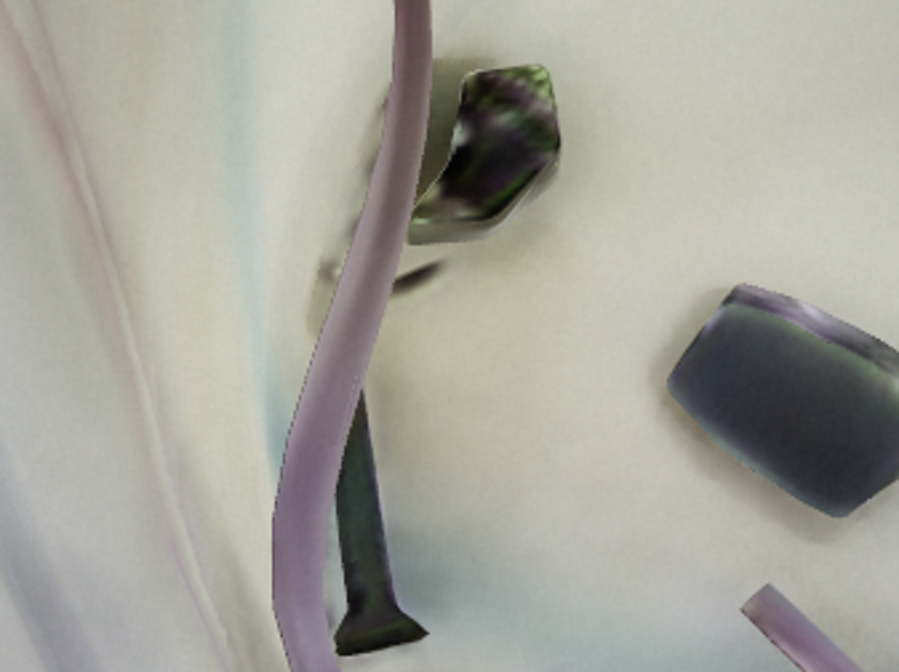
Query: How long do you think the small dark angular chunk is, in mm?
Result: Around 16 millimetres
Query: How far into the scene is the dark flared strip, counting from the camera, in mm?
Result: Around 127 millimetres
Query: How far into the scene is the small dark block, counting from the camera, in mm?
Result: Around 129 millimetres
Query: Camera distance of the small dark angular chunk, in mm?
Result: Around 131 millimetres
